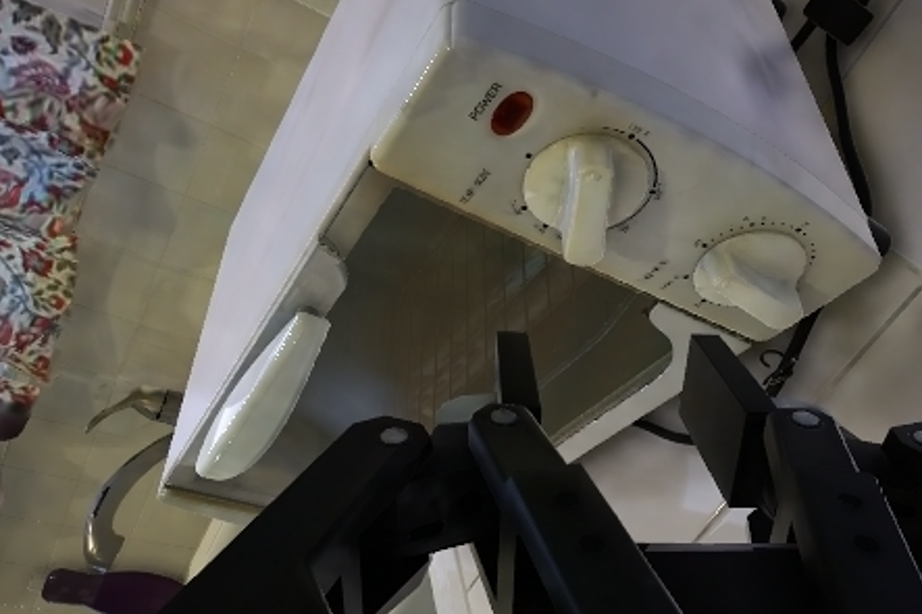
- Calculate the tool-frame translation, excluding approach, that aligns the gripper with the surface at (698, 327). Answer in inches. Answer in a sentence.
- In the gripper's frame, pointing the fingers straight at the surface at (698, 327) calls for a shift of 2.3 inches right and 1.6 inches down.
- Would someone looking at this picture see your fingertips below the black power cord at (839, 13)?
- Yes.
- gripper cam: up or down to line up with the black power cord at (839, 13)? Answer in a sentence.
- Head up to aim at the black power cord at (839, 13).
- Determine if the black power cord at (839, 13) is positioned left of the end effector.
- No
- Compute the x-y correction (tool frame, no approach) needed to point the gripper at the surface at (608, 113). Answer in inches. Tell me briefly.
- Just 0.3 inches right and 2.0 inches up.
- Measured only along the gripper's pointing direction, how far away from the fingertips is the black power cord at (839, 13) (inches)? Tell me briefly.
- 8.1 inches in the pointing direction.
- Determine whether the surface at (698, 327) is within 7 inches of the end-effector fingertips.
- Yes
